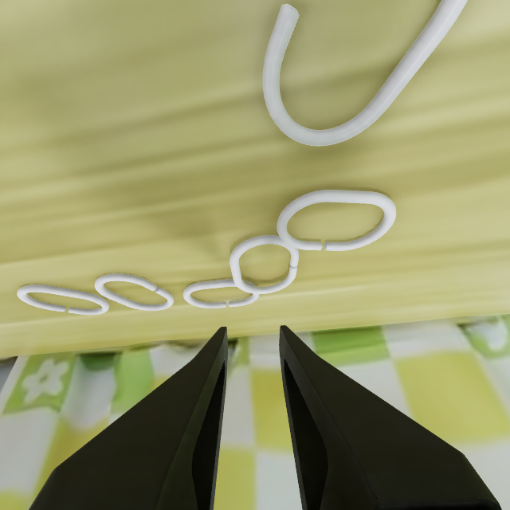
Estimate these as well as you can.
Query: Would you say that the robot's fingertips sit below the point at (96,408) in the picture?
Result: No.
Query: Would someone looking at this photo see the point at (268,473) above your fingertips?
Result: No.
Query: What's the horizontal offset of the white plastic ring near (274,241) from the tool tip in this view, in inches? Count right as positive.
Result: +0.4
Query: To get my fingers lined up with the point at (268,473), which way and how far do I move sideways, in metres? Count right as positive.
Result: +0.013
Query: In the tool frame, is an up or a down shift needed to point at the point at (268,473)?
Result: down
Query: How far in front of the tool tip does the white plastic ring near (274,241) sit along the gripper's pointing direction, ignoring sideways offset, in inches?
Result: 0.9
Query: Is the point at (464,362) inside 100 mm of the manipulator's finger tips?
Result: No.
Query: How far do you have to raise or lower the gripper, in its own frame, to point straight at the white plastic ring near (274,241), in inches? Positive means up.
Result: +1.6
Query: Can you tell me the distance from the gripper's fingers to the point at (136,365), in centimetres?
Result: 22.4
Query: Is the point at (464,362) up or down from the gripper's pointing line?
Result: down
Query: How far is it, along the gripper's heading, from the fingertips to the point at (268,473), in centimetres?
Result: 2.4
